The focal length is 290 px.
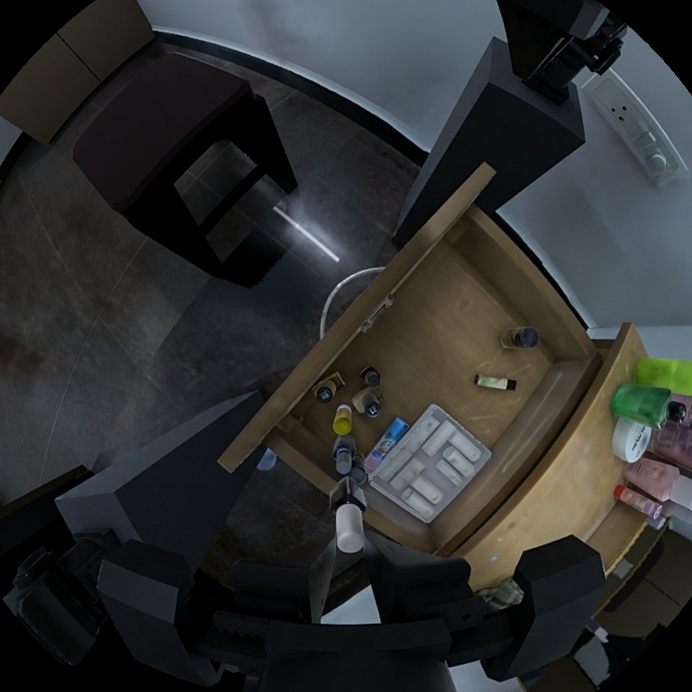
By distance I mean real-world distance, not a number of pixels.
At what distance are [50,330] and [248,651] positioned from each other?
4.664 feet

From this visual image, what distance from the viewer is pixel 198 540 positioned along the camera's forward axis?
11.40 inches

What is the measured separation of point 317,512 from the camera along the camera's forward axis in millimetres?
846

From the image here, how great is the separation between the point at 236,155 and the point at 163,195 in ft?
1.72

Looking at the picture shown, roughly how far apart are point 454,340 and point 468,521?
0.21 metres

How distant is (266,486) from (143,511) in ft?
2.19

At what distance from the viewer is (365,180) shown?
81.3 cm

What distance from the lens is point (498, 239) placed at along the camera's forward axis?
26.1cm

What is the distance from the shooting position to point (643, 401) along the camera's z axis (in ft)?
0.56

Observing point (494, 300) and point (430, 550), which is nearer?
point (430, 550)

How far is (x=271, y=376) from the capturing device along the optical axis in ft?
2.71

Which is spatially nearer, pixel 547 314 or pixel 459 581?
pixel 459 581

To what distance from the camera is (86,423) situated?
81.0 centimetres

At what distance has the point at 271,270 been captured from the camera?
815mm

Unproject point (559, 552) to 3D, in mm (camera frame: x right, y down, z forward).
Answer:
(78, 75, 68)

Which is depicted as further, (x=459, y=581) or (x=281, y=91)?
(x=281, y=91)

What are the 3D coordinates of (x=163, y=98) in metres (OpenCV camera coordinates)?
(-0.358, -0.486, 0.351)

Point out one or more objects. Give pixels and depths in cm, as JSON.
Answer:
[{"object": "dark stool", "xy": [182, 112], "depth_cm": 35.5}, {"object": "white capped bottle", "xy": [356, 496], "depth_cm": 18.3}, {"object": "green bottle", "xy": [654, 401], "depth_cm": 15.9}, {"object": "pink bottle", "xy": [640, 475], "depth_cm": 19.1}]
